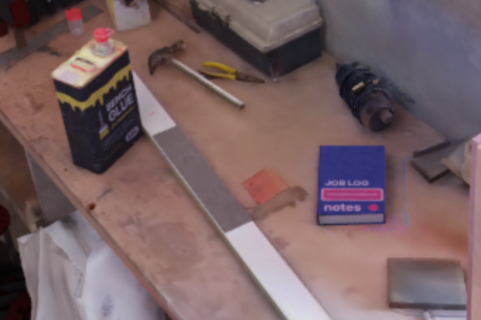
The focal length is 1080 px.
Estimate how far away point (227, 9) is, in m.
2.64
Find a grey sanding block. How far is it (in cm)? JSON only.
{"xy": [449, 288], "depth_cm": 201.2}
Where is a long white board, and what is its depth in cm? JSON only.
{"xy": [289, 299], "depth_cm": 201.8}
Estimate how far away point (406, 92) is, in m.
2.44
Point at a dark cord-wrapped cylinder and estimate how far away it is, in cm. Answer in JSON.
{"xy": [365, 94], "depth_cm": 239.2}
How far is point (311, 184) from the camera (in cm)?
229.6
